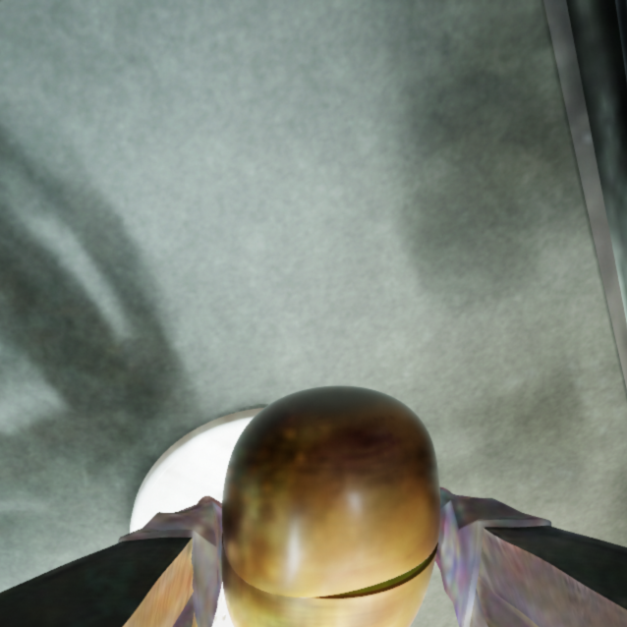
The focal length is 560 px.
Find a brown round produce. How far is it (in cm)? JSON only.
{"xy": [370, 513], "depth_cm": 9.3}
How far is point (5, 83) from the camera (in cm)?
19.5
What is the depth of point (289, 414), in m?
0.103
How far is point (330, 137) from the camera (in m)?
0.216
